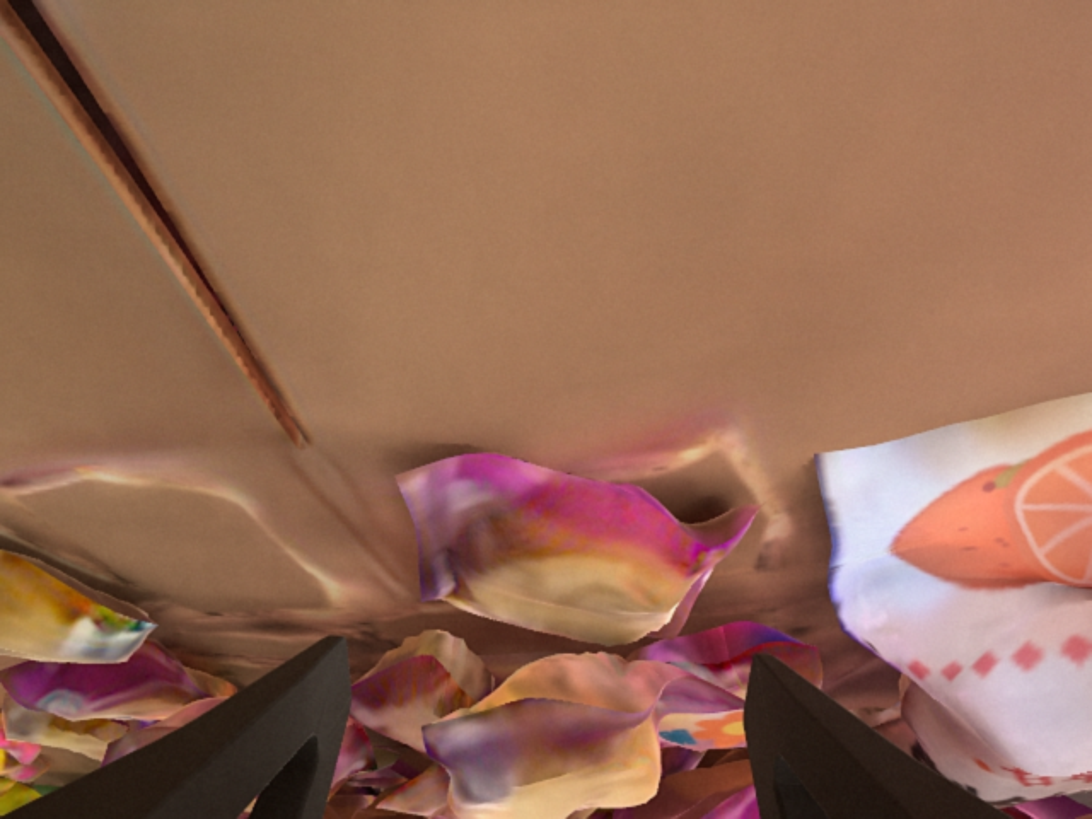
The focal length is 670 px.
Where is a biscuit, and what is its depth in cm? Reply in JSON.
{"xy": [512, 557], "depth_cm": 10.9}
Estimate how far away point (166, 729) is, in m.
0.137
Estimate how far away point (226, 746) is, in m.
0.069
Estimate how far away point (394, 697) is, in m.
0.138
